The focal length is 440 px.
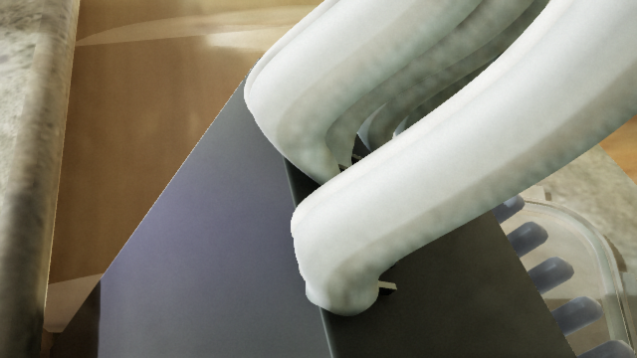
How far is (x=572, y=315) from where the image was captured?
0.653 ft

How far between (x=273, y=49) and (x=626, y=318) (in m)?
0.333

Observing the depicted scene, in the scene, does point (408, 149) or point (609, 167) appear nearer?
point (408, 149)

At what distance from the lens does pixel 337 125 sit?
0.125 meters

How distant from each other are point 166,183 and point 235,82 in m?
0.141

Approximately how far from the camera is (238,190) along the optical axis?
14.7cm

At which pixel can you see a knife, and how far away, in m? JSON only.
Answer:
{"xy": [594, 46], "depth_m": 0.057}

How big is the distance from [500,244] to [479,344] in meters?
0.071

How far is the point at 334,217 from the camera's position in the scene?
0.077m

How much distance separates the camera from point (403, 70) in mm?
115

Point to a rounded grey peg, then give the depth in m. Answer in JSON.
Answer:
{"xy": [582, 306], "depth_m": 0.197}

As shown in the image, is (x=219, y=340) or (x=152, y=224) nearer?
(x=219, y=340)

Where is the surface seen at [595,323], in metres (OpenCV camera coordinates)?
(0.197, 0.103, 0.315)

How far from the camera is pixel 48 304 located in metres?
0.303

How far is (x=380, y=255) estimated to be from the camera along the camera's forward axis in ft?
0.260

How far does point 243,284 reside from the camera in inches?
5.11

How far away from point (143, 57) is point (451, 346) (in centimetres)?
46.0

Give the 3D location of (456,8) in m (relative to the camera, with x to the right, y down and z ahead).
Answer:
(0.028, -0.035, 0.090)

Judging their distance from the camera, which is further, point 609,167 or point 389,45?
point 609,167
